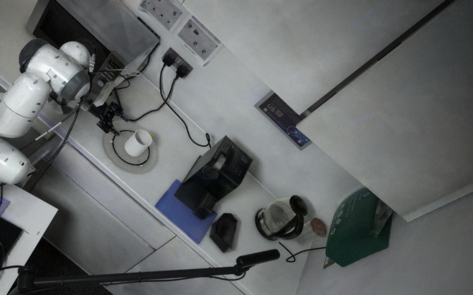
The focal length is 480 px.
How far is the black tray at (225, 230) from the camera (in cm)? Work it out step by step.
Real size ≈ 16.5 cm
Edges: (219, 248), (226, 213)
Apparent size = √((226 - 219)² + (248 - 213)²) = 36 px
Depth = focal length × real size / apparent size = 480 × 16.5 / 36 = 220.0 cm
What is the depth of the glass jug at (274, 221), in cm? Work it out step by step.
Real size ≈ 26.1 cm
Edges: (256, 226), (307, 213)
Apparent size = √((307 - 256)² + (226 - 213)²) = 53 px
Depth = focal length × real size / apparent size = 480 × 26.1 / 53 = 236.4 cm
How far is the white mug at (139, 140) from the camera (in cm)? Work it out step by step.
Real size ≈ 12.4 cm
Edges: (128, 154), (147, 132)
Apparent size = √((147 - 128)² + (154 - 132)²) = 29 px
Depth = focal length × real size / apparent size = 480 × 12.4 / 29 = 205.2 cm
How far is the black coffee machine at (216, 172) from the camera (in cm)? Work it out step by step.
Real size ≈ 35.4 cm
Edges: (186, 205), (240, 148)
Apparent size = √((240 - 186)² + (205 - 148)²) = 79 px
Depth = focal length × real size / apparent size = 480 × 35.4 / 79 = 215.1 cm
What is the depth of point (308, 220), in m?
2.52
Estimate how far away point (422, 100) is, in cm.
156.2
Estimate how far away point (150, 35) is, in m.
2.15
